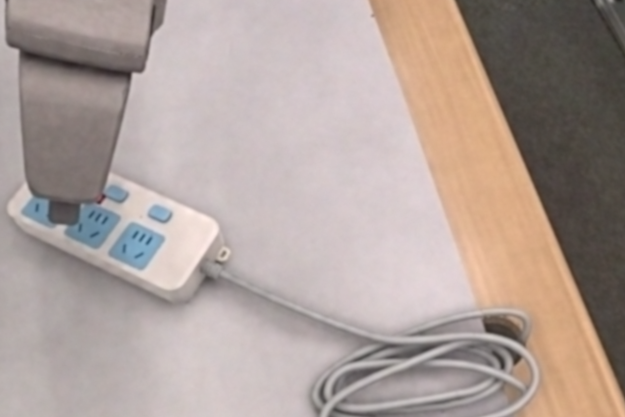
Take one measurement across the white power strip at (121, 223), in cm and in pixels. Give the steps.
Real span: about 7.4 cm
Endpoints: (101, 267), (140, 186)
Apparent span = sqrt((140 - 101)^2 + (267 - 186)^2) = 90 px
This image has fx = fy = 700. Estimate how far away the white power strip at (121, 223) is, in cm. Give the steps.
Distance from the camera = focal length * real span / apparent span = 700 * 7.4 / 90 = 57.6 cm
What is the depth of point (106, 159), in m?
0.366
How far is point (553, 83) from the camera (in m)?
1.505
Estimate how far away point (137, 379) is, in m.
0.546
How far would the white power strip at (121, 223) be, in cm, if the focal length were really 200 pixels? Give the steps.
Distance from the camera = focal length * real span / apparent span = 200 * 7.4 / 90 = 16.4 cm
